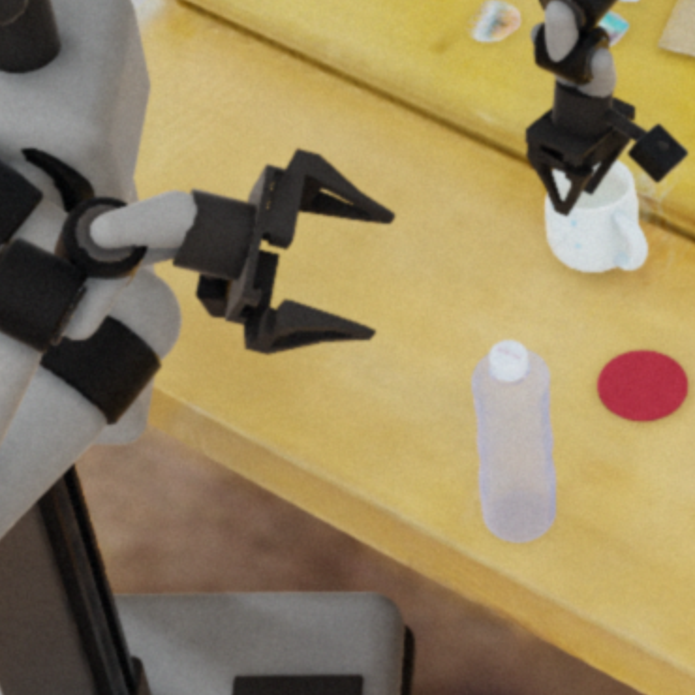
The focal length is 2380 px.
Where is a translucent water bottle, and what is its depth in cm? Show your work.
Position in the image: (511, 444)
Edges: (477, 448), (554, 444)
Apparent size = sqrt((554 - 477)^2 + (448 - 444)^2) = 77 px
Real size ≈ 6.9 cm
Depth = focal length * real size / apparent size = 2380 * 6.9 / 77 = 213.3 cm
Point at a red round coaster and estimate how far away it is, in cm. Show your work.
Position in the image: (643, 370)
Edges: (597, 386), (687, 386)
Apparent size = 687 - 597 = 90 px
Real size ≈ 8.8 cm
Depth = focal length * real size / apparent size = 2380 * 8.8 / 90 = 232.7 cm
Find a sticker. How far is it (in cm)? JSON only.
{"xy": [493, 21], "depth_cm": 260.8}
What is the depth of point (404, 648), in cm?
289.9
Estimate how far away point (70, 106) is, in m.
1.85
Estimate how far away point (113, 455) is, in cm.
322.5
